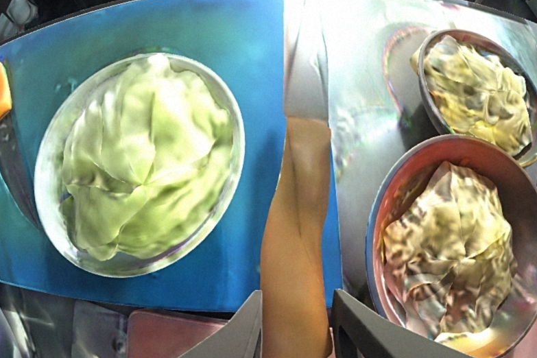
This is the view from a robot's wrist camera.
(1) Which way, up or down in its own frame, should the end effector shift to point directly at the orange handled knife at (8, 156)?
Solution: up
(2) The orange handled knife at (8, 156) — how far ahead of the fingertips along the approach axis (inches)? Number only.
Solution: 6.1
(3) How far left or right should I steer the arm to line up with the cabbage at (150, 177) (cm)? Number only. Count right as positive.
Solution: -7.8
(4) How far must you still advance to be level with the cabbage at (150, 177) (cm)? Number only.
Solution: 5.9
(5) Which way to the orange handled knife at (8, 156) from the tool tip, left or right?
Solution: left
